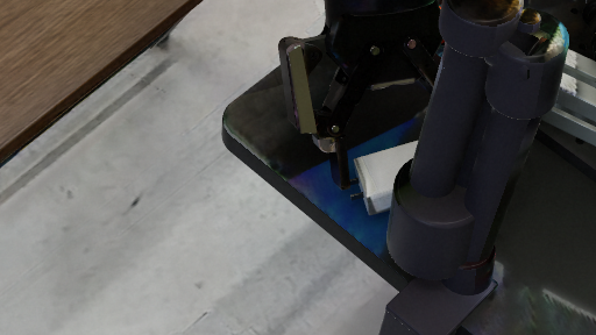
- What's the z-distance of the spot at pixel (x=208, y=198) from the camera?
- 169.9 centimetres.
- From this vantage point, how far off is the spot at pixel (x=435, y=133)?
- 71.0 centimetres.
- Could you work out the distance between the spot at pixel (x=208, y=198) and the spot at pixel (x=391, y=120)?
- 82.5 centimetres.
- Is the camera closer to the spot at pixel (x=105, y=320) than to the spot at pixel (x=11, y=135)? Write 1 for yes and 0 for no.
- 0
